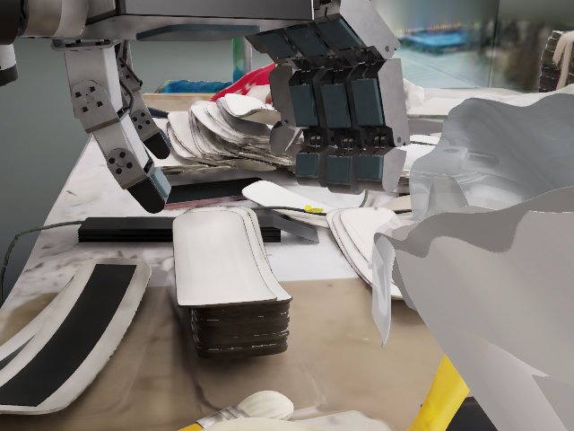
the dark cable at pixel (4, 268) / the elongated rounded strip at pixel (73, 338) distance:
29.5 cm
lens-to-spot at pixel (386, 386) distance:
50.9 cm
the dark cable at pixel (4, 268) range from camera:
80.5 cm
